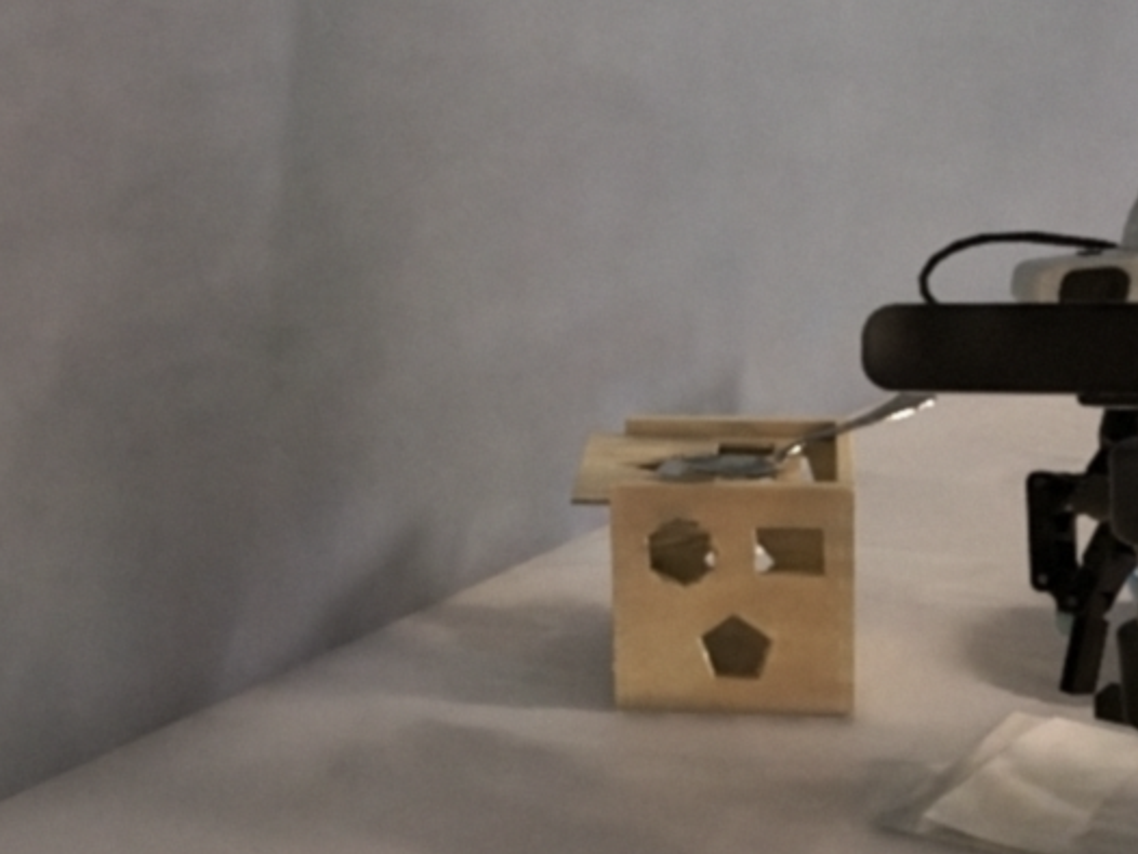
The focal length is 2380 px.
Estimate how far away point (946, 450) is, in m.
1.861
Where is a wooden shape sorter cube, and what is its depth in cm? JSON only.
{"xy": [801, 658], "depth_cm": 138.0}
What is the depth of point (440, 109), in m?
1.531
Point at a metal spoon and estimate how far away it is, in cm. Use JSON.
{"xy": [719, 463], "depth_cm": 141.5}
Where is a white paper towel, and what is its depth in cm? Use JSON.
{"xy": [1128, 794], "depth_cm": 126.8}
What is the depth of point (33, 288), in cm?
130.1
